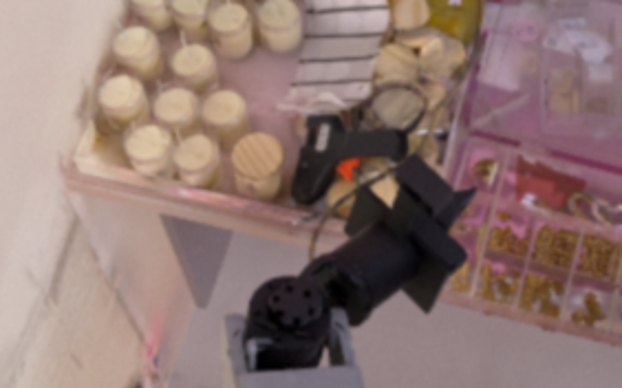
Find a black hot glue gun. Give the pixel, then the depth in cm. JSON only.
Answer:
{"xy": [327, 157], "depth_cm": 116.6}

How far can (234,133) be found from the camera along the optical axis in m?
1.186

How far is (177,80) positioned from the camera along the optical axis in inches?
47.78

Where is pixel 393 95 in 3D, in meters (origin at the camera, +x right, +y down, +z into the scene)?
(0.090, -0.107, 1.187)

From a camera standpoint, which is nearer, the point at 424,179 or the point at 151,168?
the point at 424,179

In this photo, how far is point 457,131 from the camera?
1.222 m

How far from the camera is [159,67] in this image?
124.9 centimetres

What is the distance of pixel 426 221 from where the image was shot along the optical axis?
34.60 inches

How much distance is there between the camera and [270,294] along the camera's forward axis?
2.680ft

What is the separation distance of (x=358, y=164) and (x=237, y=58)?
0.706 feet

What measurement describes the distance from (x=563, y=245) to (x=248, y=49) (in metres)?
0.425

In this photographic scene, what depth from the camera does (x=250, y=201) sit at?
3.830ft

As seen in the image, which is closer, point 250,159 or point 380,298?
point 380,298

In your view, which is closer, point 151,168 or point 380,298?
point 380,298

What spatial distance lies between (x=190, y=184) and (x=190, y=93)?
99 millimetres

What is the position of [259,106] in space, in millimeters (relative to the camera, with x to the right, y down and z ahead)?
(-59, -99, 1244)

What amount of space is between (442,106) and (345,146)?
0.112 metres

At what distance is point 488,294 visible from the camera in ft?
3.717
